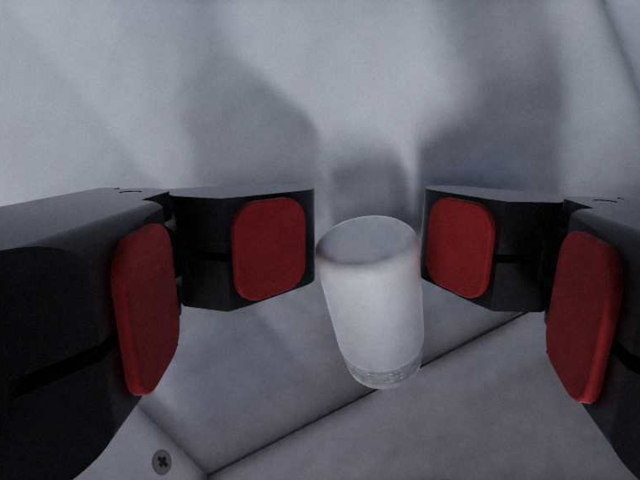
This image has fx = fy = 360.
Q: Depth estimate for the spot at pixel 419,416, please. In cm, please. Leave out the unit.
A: 17.6
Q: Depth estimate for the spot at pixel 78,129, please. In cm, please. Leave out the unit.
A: 18.3
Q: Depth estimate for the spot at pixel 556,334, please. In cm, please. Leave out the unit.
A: 8.3
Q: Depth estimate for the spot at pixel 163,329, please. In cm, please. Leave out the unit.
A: 8.6
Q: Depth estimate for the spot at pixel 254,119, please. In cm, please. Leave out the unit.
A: 17.3
